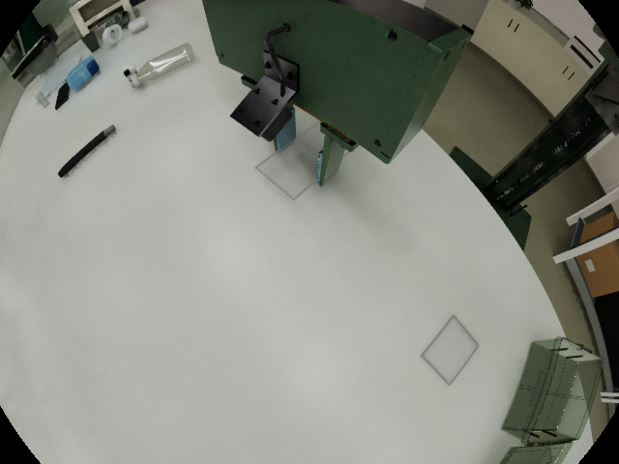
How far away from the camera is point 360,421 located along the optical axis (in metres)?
0.16

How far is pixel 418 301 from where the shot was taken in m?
0.20

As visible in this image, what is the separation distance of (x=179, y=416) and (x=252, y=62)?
0.29 meters

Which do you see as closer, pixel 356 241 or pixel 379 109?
pixel 379 109

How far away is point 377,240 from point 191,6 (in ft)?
2.76

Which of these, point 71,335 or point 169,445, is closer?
point 169,445

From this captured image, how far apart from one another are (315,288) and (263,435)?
0.14 meters

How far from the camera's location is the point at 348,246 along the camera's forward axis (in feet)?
0.71

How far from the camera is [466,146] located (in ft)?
4.05

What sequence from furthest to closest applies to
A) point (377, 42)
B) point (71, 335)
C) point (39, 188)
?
1. point (39, 188)
2. point (71, 335)
3. point (377, 42)

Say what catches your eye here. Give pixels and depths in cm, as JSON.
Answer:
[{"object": "black marker pen", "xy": [73, 160], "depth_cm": 23.4}, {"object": "clear rectangular sheet", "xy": [442, 348], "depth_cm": 18.2}, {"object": "translucent bottle", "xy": [162, 69], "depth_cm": 28.3}, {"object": "clear grey-green hinged box", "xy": [551, 362], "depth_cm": 13.1}]

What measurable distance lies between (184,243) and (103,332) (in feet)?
0.46

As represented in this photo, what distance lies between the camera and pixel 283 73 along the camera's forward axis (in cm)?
11.2

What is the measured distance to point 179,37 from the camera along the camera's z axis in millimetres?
363

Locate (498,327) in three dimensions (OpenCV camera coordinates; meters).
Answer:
(0.198, 0.100, 0.189)

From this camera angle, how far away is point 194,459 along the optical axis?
14.0 cm

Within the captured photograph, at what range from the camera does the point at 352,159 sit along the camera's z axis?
24.8 cm

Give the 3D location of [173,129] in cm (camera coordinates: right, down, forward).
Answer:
(-17.4, -13.2, 26.1)
